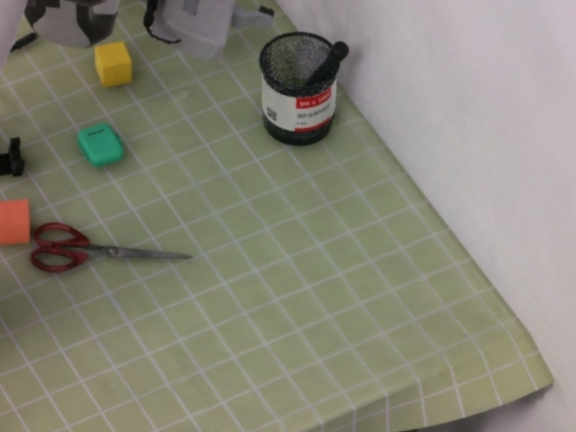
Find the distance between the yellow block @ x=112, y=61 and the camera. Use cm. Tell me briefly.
Roughly 356 centimetres from the viewpoint.
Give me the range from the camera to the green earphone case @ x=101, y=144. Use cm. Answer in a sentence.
It's roughly 350 centimetres from the lens.
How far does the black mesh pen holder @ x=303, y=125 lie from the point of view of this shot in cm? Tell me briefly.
Roughly 350 centimetres.
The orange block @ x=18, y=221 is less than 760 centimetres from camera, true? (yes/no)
Yes
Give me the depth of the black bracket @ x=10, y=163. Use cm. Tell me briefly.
Close to 350 centimetres.
